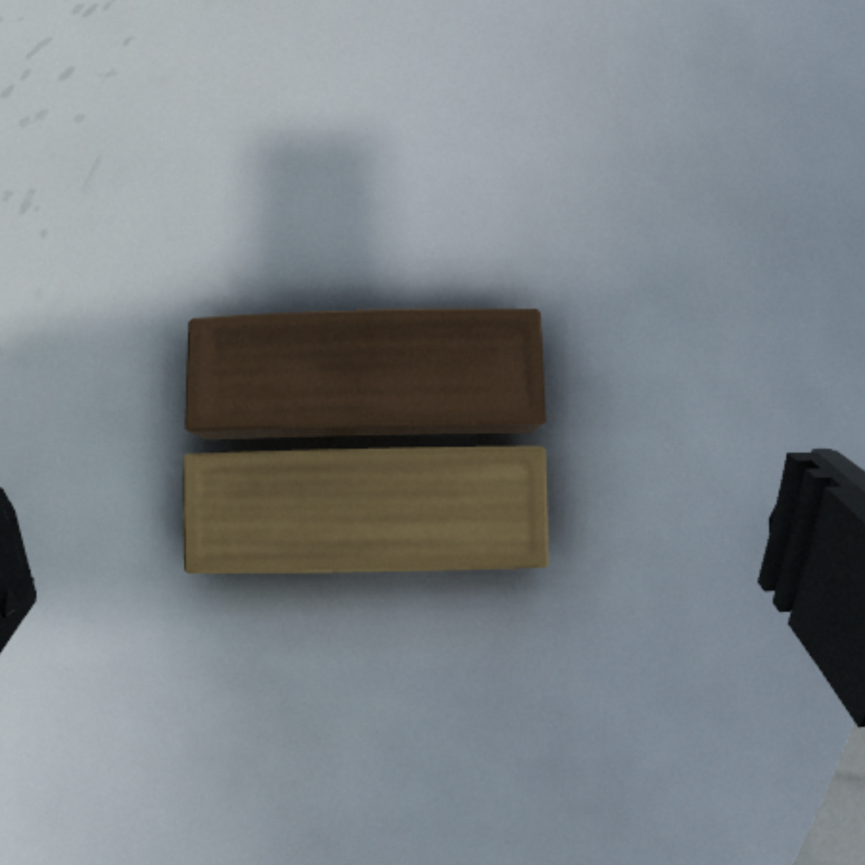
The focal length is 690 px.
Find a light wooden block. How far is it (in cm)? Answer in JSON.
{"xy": [409, 526], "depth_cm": 12.2}
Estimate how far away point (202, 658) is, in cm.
13.4
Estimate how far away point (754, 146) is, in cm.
14.0
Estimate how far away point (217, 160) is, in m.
0.138
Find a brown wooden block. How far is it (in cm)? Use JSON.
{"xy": [296, 369], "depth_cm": 12.3}
